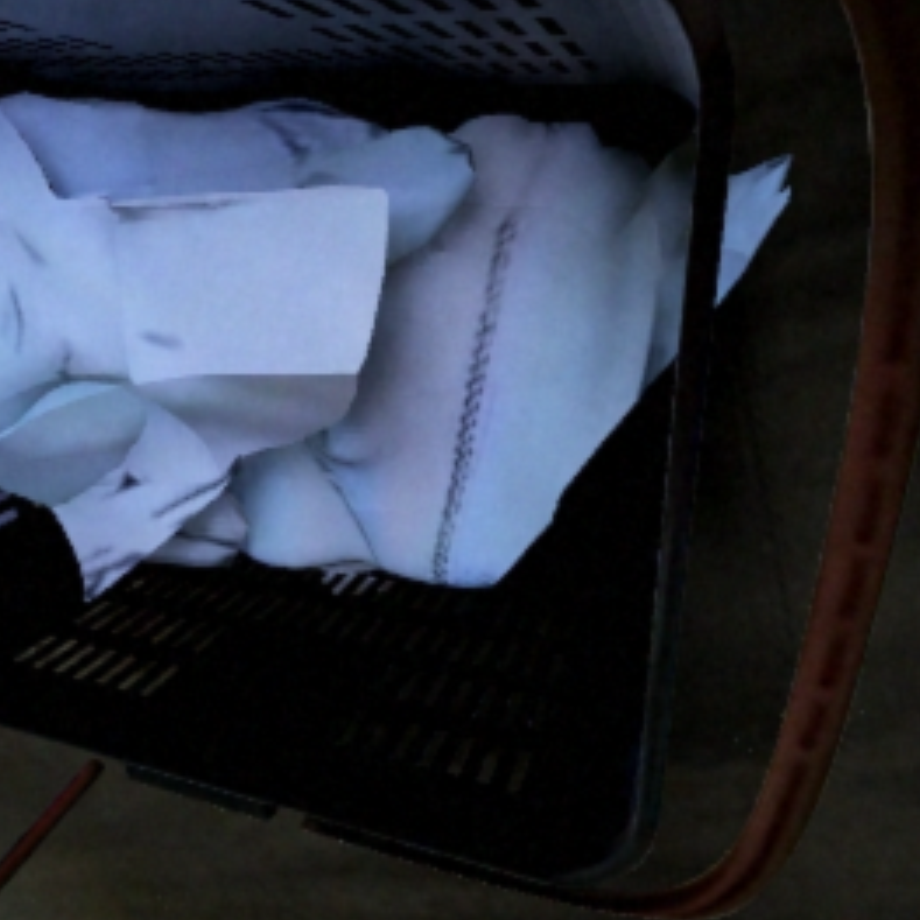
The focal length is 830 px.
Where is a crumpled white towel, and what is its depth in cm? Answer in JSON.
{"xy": [169, 306], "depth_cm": 28.4}
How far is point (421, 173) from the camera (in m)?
0.283
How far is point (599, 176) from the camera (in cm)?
31.5
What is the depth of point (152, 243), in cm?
28.1
